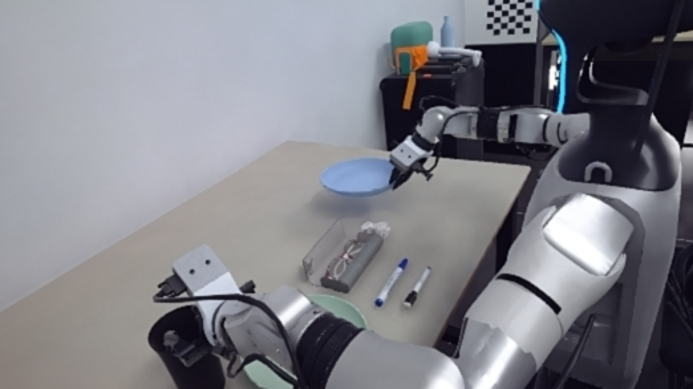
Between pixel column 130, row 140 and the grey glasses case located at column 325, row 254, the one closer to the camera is the grey glasses case located at column 325, row 254.
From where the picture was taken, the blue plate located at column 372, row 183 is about one hundred one centimetres away.
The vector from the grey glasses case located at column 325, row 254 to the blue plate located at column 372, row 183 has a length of twenty-three centimetres.
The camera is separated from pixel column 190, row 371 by fifty-seven centimetres.
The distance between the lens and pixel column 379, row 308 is seventy-four centimetres.
